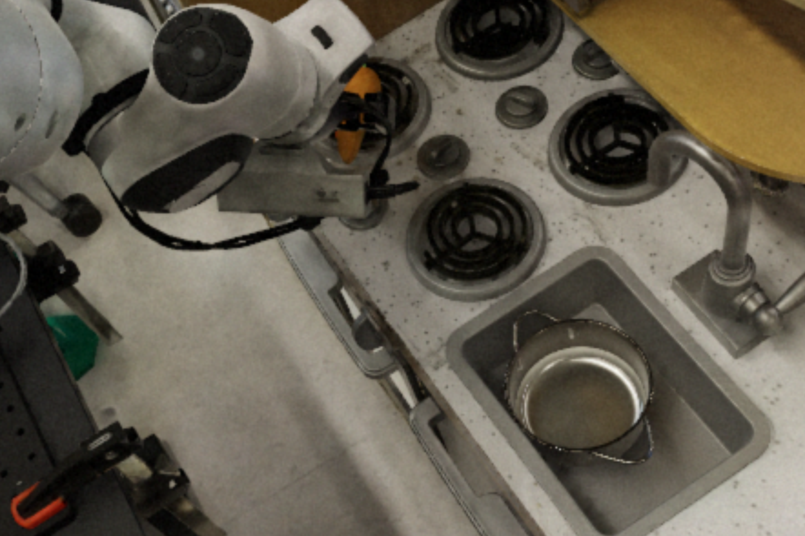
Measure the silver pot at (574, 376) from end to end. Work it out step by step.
True size ~ 13.3 cm
Endpoints: (579, 319), (579, 466)
Size in pixels = 466 - 319 = 147 px
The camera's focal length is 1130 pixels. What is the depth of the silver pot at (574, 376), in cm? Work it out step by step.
Depth = focal length * true size / size in pixels = 1130 * 13.3 / 147 = 102.2 cm
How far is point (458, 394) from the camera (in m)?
1.003
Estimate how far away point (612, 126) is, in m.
1.091
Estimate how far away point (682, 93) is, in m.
0.806
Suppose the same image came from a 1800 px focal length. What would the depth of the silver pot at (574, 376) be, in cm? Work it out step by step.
Depth = focal length * true size / size in pixels = 1800 * 13.3 / 147 = 162.9 cm
